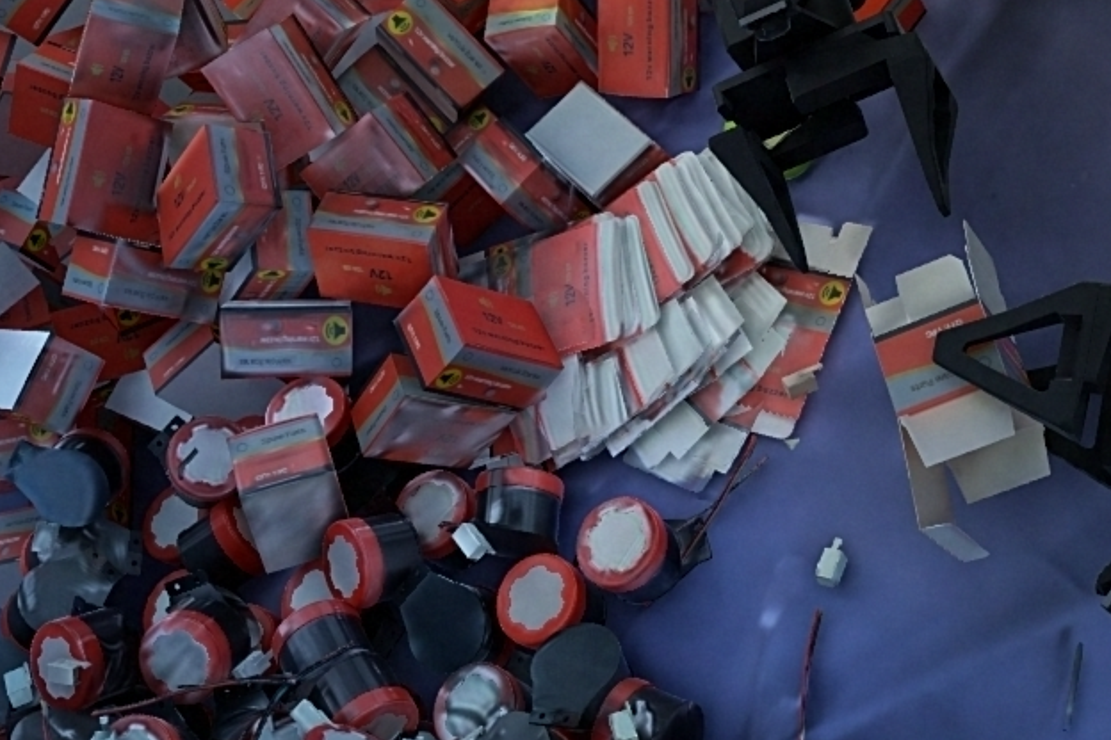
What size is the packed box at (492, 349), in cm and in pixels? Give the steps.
True span ≈ 10.4 cm
Endpoints: (393, 322), (562, 369)
Span in pixels = √((562 - 393)² + (369 - 322)²) = 175 px
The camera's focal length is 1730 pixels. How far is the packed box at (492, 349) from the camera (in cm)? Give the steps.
Depth = focal length × true span / span in pixels = 1730 × 10.4 / 175 = 102.8 cm
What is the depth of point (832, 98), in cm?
88.3
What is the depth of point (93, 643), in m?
0.97
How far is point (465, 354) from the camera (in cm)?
99.1
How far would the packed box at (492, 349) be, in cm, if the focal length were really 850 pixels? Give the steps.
Depth = focal length × true span / span in pixels = 850 × 10.4 / 175 = 50.5 cm
